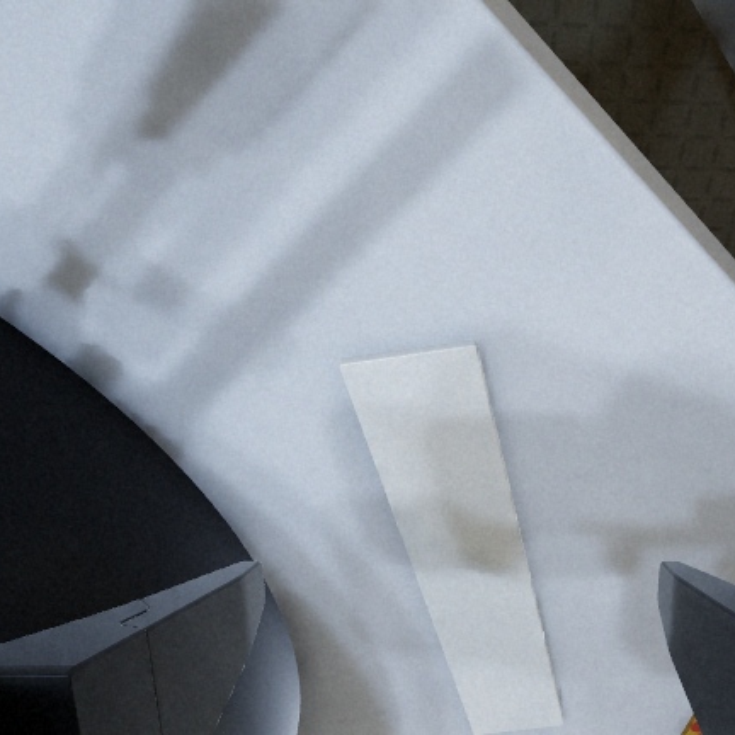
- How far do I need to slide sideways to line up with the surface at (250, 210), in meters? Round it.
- left: 0.05 m
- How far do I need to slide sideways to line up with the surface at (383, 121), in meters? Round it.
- left: 0.02 m
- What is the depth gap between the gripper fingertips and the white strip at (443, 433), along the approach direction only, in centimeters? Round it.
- 7 cm
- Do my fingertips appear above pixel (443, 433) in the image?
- no
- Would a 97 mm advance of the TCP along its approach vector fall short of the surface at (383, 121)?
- no
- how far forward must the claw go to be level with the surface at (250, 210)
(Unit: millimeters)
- 48 mm
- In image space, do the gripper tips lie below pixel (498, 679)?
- no
